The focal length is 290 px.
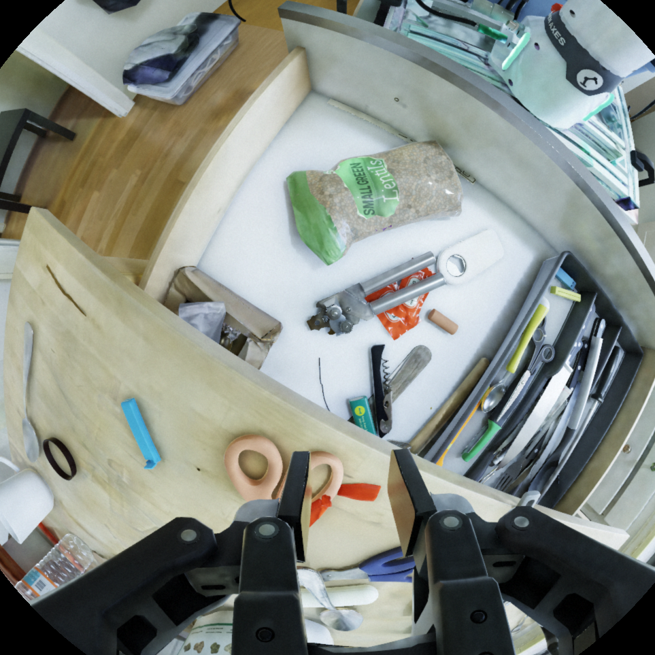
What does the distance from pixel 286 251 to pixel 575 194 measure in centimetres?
36.3

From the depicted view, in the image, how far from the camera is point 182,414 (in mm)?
190

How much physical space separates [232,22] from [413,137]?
1324 mm

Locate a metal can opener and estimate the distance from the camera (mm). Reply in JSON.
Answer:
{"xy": [345, 313], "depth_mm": 352}

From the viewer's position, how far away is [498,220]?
337mm

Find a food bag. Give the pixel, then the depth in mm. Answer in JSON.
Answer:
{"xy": [394, 191], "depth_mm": 291}

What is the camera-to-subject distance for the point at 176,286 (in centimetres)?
31.6

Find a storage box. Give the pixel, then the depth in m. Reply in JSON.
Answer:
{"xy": [224, 39], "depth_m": 0.742}

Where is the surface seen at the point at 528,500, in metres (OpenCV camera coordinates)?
(0.182, 0.160, 0.183)

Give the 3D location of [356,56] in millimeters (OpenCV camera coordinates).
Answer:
(30, -294, 211)

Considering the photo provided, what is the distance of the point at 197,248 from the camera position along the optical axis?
33.8cm

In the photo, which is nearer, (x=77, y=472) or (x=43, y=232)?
(x=43, y=232)

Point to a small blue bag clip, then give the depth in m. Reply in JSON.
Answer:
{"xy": [139, 424], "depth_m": 0.184}

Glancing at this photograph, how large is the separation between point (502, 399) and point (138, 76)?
175.6 centimetres

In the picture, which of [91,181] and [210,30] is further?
[91,181]

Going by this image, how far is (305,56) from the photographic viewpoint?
23.8cm

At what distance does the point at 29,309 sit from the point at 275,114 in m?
0.371

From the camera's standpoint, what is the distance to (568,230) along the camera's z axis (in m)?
0.273

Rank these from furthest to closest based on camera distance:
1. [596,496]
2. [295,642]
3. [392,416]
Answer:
[596,496]
[392,416]
[295,642]

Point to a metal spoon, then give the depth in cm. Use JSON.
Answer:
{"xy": [349, 618], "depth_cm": 22.5}

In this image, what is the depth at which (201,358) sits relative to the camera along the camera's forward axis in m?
0.182

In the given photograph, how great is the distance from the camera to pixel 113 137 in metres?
0.978
